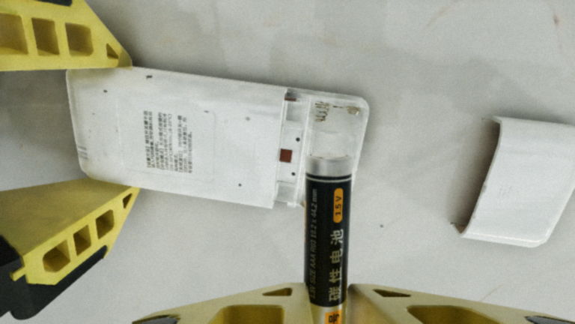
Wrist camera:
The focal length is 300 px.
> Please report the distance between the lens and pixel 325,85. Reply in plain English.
Looks like 5.1 in.
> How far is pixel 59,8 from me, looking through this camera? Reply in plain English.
3.8 in from the camera.
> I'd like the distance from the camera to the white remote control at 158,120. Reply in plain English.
Maybe 4.9 in.
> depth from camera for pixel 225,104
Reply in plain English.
Its depth is about 4.7 in.
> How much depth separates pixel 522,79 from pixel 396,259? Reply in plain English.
It's 1.5 in farther away.
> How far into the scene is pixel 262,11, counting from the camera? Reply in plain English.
The depth is 4.9 in.
